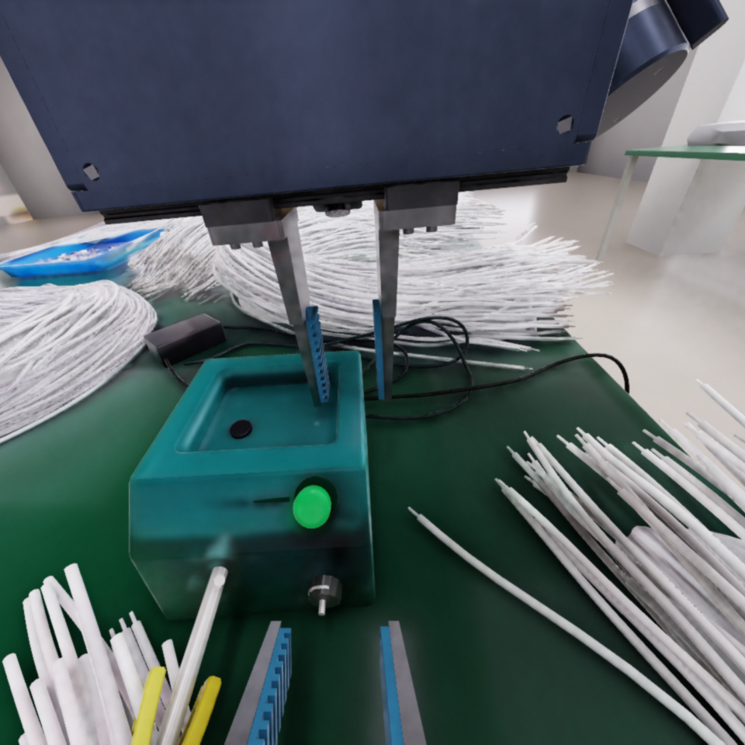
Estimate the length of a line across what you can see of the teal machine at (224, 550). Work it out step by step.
True span ≈ 9.9 cm
Edge pixels: (129, 556), (372, 541)
Span in pixels = √((372 - 129)² + (556 - 541)²) = 243 px
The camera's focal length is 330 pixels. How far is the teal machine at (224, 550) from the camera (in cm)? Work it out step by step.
Distance from the camera = focal length · true span / span in pixels = 330 · 9.9 / 243 = 13.4 cm
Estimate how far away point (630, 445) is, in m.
0.212
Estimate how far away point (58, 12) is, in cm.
8.0
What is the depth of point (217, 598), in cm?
12.7
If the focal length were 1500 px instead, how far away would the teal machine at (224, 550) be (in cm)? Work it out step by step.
Distance from the camera = focal length · true span / span in pixels = 1500 · 9.9 / 243 = 61.1 cm
